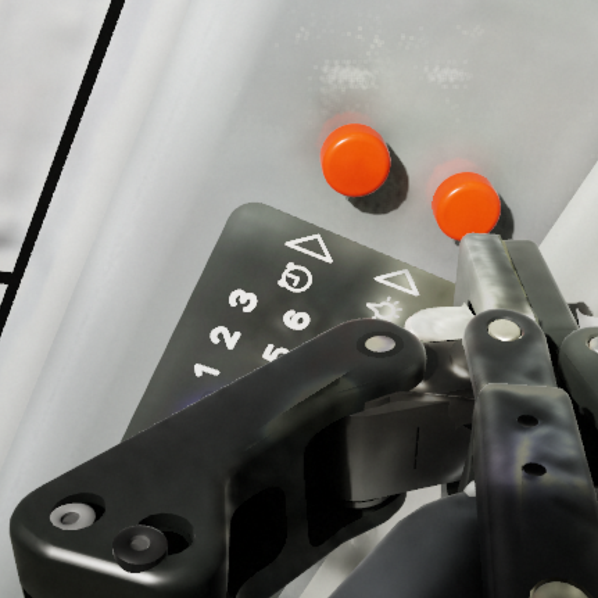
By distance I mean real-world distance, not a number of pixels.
Straight-line distance, the spot at (428, 484) to the spot at (290, 330)? Round it.
Answer:
4 inches
What's the depth to the spot at (276, 233)? Round it.
Answer:
8 inches
Need depth of the spot at (412, 275) from the camera. Round it.
Answer:
8 inches
How far is the spot at (188, 466) from where the picture was taken? Round it.
Answer:
4 inches
